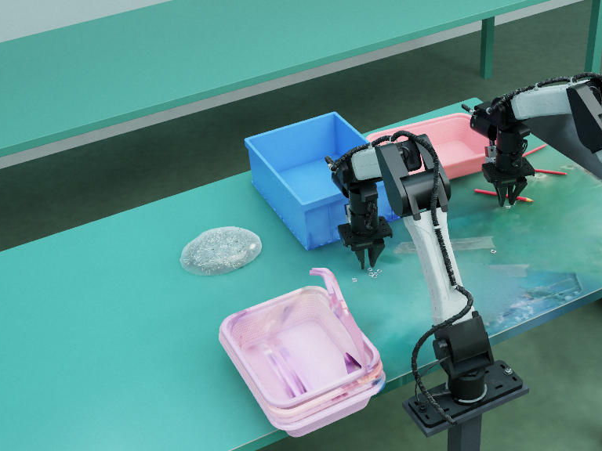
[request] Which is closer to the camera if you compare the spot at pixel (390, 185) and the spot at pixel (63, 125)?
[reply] the spot at pixel (390, 185)
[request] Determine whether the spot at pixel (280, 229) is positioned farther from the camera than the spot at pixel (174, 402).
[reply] yes
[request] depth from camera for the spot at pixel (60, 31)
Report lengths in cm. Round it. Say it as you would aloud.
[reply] three hundred ten centimetres
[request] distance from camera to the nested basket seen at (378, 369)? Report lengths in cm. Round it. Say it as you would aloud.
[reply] one hundred forty-eight centimetres
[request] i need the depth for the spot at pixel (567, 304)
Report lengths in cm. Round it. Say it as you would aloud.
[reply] one hundred seventy-one centimetres
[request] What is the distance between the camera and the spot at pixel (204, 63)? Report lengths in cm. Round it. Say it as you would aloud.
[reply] two hundred seventy-seven centimetres
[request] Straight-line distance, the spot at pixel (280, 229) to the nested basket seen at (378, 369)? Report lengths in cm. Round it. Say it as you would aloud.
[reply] sixty centimetres
